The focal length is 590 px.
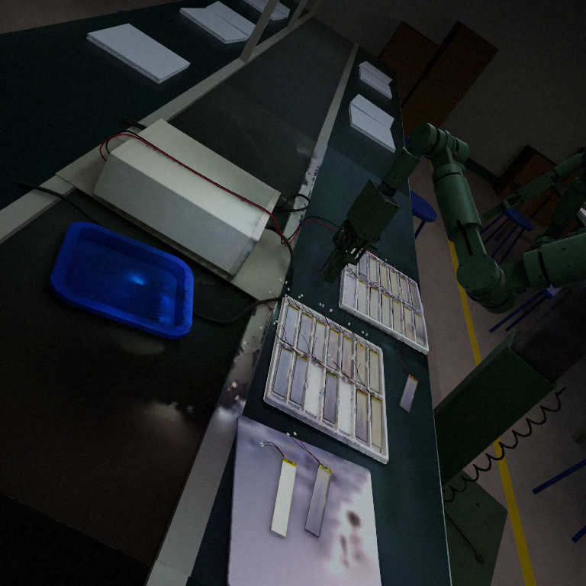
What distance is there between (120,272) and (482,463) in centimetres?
210.2

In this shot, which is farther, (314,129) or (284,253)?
(314,129)

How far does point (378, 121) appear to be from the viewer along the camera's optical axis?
3017mm

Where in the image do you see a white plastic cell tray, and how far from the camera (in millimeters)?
[348, 276], 1452 millimeters

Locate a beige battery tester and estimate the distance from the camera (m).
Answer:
(204,217), 1.122 m

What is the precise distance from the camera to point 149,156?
1158 mm

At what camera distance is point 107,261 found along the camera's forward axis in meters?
1.04

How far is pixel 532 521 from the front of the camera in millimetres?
2481

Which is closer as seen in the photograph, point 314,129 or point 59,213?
point 59,213

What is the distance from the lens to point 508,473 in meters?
2.66

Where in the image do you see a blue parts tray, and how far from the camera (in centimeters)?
[105, 267], 102.4 centimeters

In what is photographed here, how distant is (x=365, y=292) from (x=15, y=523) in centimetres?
96.3

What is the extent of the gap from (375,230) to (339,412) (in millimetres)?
381

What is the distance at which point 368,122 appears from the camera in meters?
2.86

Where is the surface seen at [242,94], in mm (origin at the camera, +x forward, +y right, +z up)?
(2215, -191, 747)

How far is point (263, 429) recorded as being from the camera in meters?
0.91

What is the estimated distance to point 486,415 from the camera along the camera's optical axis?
1467 millimetres

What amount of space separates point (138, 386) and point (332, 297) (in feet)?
1.98

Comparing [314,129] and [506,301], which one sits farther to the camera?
[314,129]

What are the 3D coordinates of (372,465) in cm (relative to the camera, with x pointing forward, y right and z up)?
(99.1, 13.5, -29.0)
